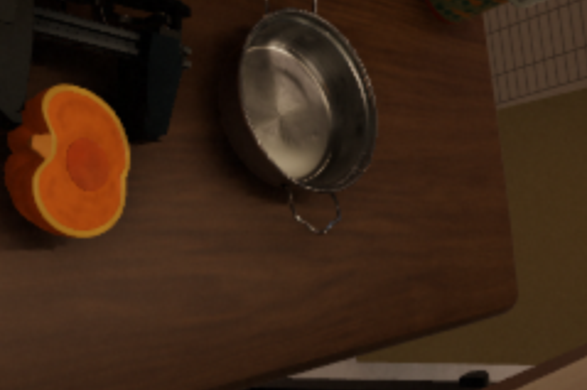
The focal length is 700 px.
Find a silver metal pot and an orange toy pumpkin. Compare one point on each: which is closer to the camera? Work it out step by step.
Silver metal pot: at (291, 55), depth ≈ 40.2 cm
Orange toy pumpkin: at (47, 187), depth ≈ 26.2 cm
Depths: 26.2 < 40.2
Closer to the camera: orange toy pumpkin
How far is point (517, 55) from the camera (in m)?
1.12
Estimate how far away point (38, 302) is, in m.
0.29
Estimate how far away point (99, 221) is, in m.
0.28
